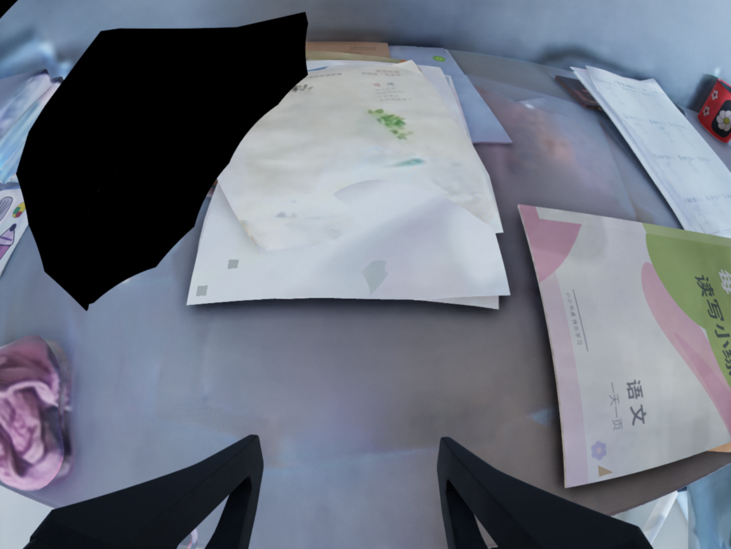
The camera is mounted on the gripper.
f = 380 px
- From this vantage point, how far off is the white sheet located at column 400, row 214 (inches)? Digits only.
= 10.1
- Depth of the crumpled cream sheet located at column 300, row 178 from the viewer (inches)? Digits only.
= 10.6
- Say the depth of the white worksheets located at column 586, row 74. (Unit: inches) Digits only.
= 16.6
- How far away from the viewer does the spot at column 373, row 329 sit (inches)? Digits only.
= 9.2
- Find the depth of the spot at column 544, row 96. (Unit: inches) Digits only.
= 16.3
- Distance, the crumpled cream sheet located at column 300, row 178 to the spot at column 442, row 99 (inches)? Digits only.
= 6.8
